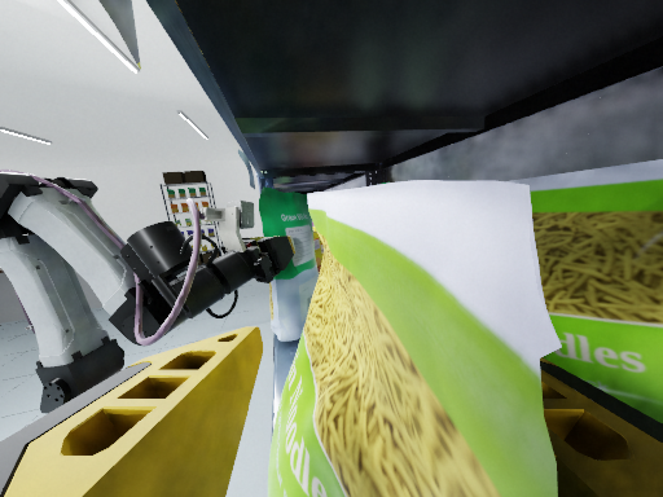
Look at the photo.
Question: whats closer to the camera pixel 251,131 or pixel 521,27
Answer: Pixel 521,27

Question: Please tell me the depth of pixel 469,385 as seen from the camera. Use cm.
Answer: Around 2.1 cm

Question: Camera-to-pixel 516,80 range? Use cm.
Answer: Around 24.0 cm

